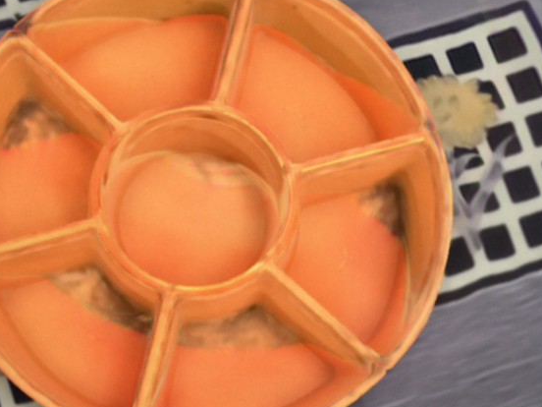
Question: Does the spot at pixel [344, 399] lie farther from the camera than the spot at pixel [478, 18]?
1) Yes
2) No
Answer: 2) No

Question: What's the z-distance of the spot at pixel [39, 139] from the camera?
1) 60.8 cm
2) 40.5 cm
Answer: 1) 60.8 cm

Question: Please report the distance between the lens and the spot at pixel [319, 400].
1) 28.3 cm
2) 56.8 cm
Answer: 2) 56.8 cm

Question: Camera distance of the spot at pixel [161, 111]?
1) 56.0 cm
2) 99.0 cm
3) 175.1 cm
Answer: 1) 56.0 cm

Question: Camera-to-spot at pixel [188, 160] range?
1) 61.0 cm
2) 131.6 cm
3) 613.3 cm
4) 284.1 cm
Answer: 1) 61.0 cm

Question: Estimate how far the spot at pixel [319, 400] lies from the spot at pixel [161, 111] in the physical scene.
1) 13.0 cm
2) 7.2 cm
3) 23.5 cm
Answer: 1) 13.0 cm

